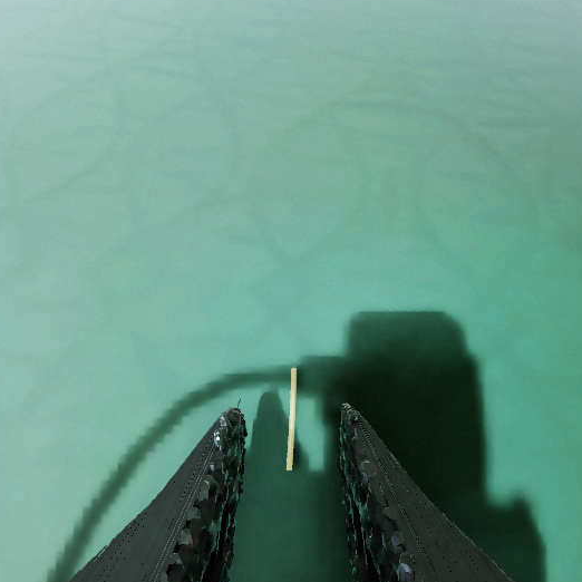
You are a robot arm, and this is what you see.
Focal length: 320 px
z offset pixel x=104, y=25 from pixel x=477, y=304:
0.082 meters
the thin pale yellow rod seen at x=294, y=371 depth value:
0.117 meters
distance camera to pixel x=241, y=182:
0.160 meters
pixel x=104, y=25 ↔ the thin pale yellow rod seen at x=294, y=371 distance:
0.248 meters
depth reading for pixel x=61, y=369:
0.119 meters
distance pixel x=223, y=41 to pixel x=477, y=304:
0.211 meters
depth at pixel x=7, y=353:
0.121 meters
